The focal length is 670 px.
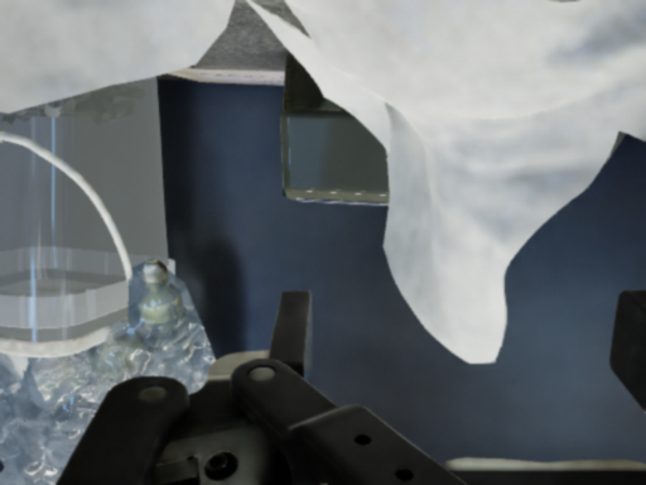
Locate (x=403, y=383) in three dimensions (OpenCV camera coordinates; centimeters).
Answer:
(8.9, 15.7, 74.3)

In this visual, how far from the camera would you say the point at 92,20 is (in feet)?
0.411

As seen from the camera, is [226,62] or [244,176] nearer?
[226,62]

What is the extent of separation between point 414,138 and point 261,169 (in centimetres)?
54.4

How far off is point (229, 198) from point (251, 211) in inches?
1.19

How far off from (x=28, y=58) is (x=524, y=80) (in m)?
0.098

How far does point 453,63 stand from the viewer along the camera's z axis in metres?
0.133

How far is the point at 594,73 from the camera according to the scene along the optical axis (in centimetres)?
14.5

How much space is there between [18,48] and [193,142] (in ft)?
2.112

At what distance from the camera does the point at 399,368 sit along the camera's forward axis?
0.742 meters

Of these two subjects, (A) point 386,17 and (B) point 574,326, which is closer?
(A) point 386,17

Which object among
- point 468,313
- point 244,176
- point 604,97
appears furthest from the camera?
point 244,176

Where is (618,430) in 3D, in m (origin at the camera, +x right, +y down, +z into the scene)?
(0.312, 0.198, 0.702)

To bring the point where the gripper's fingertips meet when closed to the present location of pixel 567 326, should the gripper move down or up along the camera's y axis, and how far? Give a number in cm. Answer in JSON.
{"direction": "down", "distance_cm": 7.1}

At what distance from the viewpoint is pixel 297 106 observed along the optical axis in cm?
44.9

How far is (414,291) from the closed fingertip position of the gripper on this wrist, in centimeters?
5.2

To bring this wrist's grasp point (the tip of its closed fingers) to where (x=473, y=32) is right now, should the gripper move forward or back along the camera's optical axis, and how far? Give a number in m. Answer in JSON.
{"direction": "back", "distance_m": 0.045}

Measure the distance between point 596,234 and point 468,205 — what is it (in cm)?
57.0

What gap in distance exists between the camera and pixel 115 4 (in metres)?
0.125

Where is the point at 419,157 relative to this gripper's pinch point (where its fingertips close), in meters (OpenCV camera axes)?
(-0.003, -0.044, 0.040)

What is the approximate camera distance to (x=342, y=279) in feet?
2.433

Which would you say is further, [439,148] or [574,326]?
[574,326]

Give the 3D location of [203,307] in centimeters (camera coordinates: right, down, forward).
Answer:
(-14.0, 7.6, 78.0)

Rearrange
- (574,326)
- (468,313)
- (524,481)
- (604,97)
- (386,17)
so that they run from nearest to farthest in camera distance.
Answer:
(524,481) < (386,17) < (604,97) < (468,313) < (574,326)

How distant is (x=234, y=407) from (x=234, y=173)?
0.648 m

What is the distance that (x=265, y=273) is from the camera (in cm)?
75.9

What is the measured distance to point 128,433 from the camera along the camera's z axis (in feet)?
0.334
